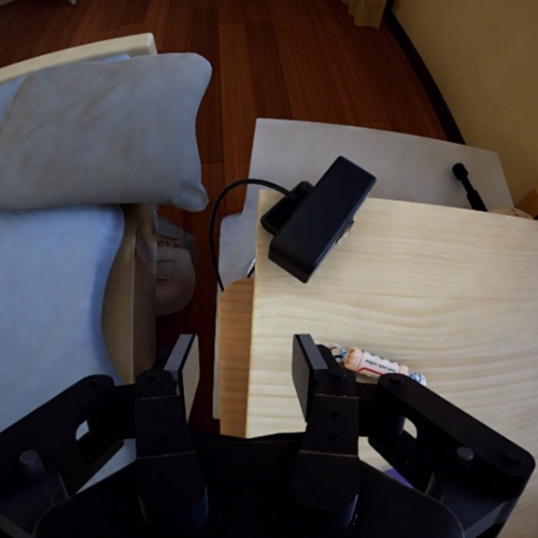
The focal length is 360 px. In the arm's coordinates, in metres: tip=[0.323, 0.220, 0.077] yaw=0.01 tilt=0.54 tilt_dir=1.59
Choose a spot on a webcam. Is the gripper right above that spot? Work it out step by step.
Webcam: pixel (300, 234)
Going straight down, the gripper lands at: (245, 371)
Error right in the picture ~ 0.029 m
Error up in the picture ~ 0.067 m
Picture right, in the arm's axes = (cos(yaw), sin(yaw)) = (cos(0.01), sin(0.01)) = (1.000, 0.010)
Picture up, in the arm's axes = (-sin(yaw), cos(yaw)) = (-0.010, 1.000)
Move = error right * picture right + error up * picture up = 0.029 * (1.000, 0.010) + 0.067 * (-0.010, 1.000) = (0.028, 0.067) m
Goal = tip + move = (0.323, 0.220) + (0.028, 0.067) = (0.351, 0.287) m
Length of the move = sqrt(0.028**2 + 0.067**2) = 0.073 m
Lined up (within 0.02 m)? 0.073 >= 0.02, so no
